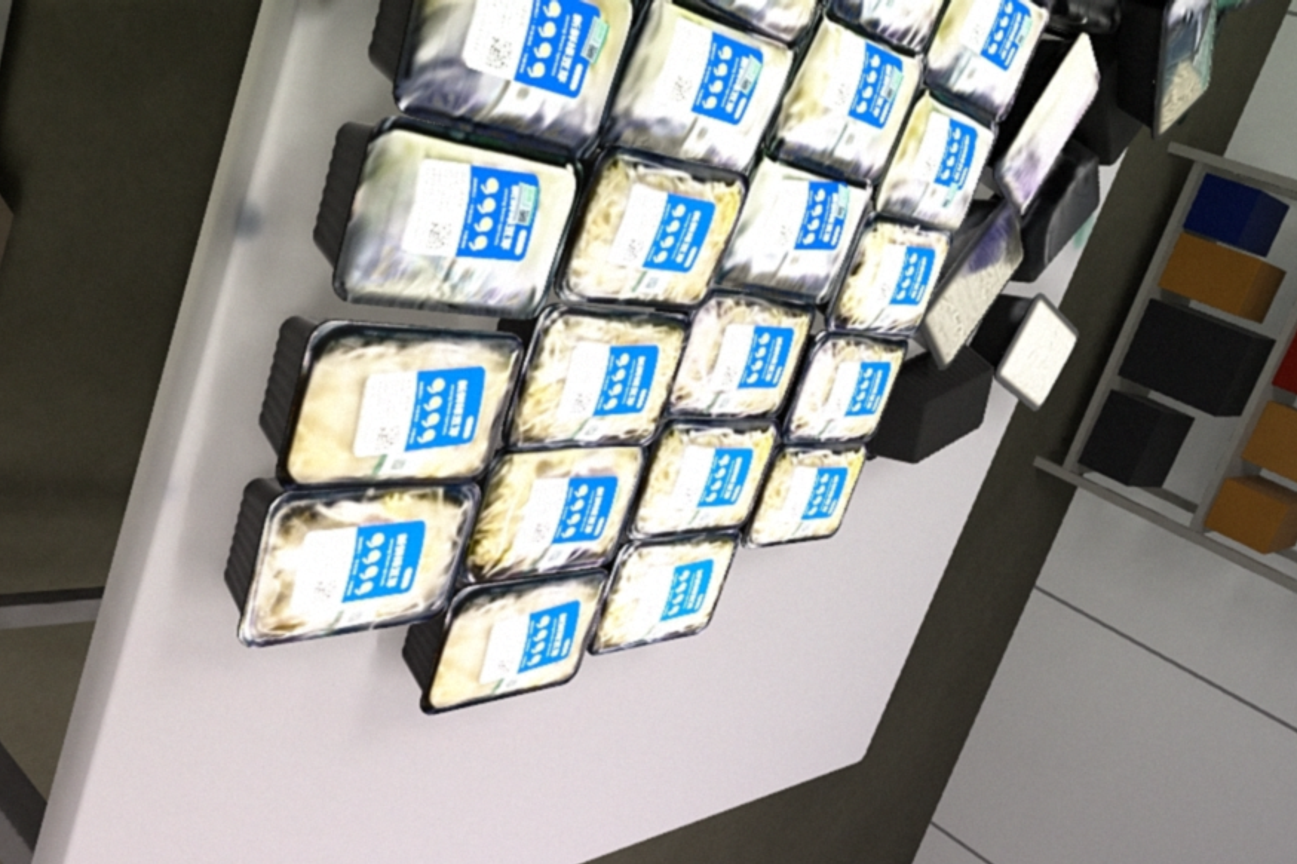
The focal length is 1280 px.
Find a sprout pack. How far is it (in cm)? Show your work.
Location: (368, 563)
Edges: (227, 561), (459, 568)
Span in the image = sqrt((459 - 227)^2 + (568 - 561)^2) = 232 px
Real span ≈ 17.3 cm
Distance from the camera = focal length * real span / span in the image = 1280 * 17.3 / 232 = 95.4 cm
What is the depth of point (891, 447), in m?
1.488
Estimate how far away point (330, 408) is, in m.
0.827
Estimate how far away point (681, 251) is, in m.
1.010
